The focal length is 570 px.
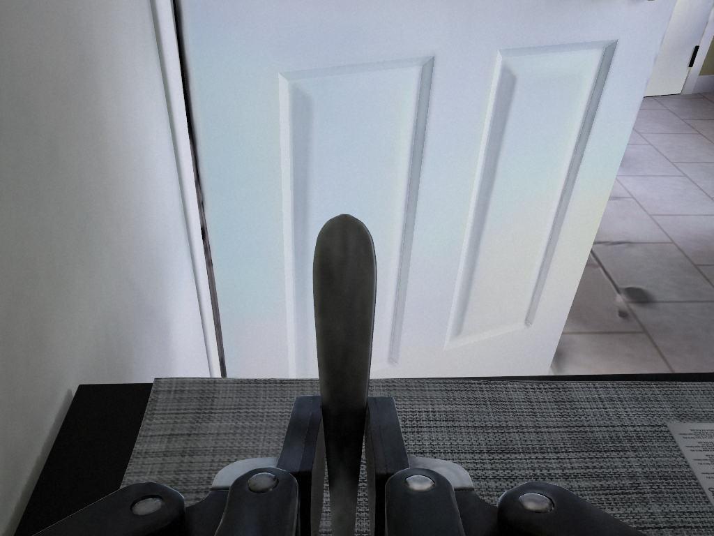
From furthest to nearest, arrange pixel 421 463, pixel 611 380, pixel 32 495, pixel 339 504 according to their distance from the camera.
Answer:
1. pixel 611 380
2. pixel 32 495
3. pixel 339 504
4. pixel 421 463

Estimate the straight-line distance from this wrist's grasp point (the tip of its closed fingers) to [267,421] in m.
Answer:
0.219

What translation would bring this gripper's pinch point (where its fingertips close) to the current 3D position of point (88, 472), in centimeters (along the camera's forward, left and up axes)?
(17.6, 14.6, -7.2)

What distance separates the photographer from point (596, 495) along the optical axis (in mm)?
319

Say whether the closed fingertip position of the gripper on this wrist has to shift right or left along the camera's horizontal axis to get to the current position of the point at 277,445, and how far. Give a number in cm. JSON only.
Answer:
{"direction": "left", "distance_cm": 4.4}

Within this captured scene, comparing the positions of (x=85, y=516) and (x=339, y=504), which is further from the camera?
(x=339, y=504)

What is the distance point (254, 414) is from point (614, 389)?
9.29 inches

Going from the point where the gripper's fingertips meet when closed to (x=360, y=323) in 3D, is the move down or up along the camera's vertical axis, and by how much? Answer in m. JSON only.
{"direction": "up", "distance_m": 0.029}

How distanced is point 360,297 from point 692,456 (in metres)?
0.308

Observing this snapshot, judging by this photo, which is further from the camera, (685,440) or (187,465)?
(685,440)

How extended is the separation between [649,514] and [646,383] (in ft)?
0.333

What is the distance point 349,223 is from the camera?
12.6cm

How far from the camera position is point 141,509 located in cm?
9.2

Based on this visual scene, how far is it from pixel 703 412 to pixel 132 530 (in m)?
0.384

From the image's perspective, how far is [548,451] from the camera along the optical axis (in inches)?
13.44

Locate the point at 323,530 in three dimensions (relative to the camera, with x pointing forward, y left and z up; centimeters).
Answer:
(29.7, 1.7, -13.6)

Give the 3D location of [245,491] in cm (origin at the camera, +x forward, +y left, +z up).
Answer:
(9.6, 1.9, -3.7)

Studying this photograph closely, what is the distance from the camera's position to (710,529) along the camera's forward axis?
0.305 metres

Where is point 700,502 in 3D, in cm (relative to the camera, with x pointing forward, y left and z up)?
(31.7, -19.0, -13.0)

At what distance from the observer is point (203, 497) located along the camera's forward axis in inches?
12.19

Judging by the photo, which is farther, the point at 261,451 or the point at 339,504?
the point at 261,451

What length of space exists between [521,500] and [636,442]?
0.986ft

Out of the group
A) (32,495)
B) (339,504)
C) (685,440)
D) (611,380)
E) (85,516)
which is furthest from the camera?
(611,380)

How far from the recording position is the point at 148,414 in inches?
13.84

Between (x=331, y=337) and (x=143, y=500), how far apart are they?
0.170ft

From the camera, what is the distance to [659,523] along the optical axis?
1.006 ft

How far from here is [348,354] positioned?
132 millimetres
